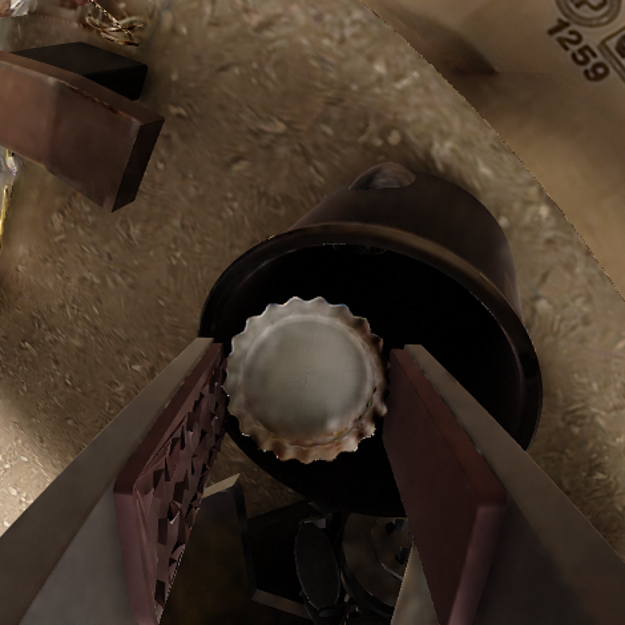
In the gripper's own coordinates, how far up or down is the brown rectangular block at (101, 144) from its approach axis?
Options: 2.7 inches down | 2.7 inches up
2.7 inches up
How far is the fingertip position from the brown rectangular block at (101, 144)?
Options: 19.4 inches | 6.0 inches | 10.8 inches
6.0 inches
